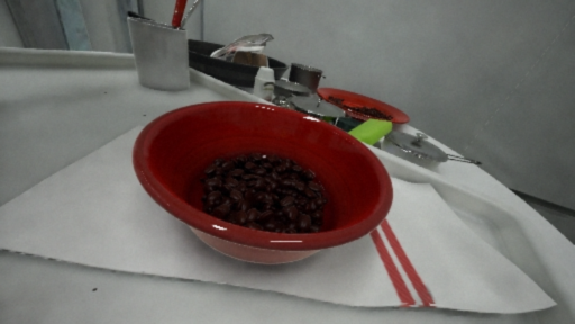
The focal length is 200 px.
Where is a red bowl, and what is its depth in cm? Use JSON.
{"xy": [162, 161], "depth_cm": 11.7}
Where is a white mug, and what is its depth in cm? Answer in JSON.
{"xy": [151, 37], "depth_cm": 29.2}
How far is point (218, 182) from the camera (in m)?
0.146
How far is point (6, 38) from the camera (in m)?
1.130
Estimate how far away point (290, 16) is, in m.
0.735
